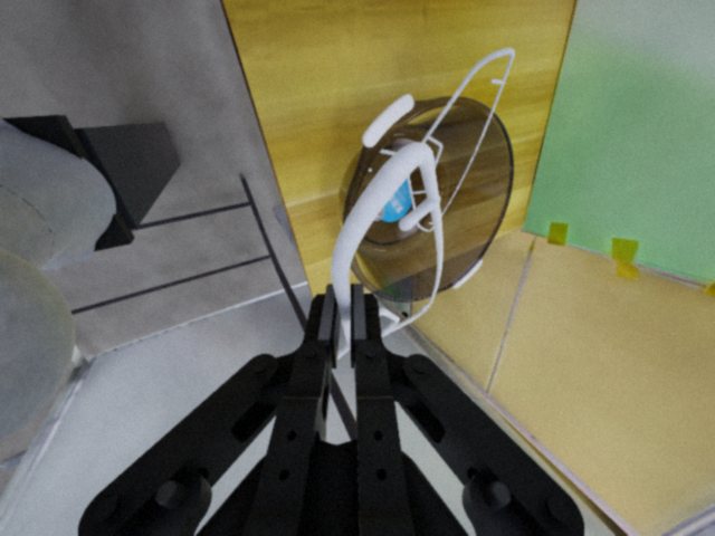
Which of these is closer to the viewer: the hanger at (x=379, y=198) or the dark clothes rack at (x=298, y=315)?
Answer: the hanger
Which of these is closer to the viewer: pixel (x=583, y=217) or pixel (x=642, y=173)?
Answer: pixel (x=642, y=173)
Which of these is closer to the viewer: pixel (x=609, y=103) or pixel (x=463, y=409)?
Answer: pixel (x=463, y=409)
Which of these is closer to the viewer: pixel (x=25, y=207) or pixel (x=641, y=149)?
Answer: pixel (x=25, y=207)
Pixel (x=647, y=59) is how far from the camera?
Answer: 52.5 centimeters
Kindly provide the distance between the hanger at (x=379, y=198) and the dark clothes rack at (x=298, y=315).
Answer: 58.2 centimeters
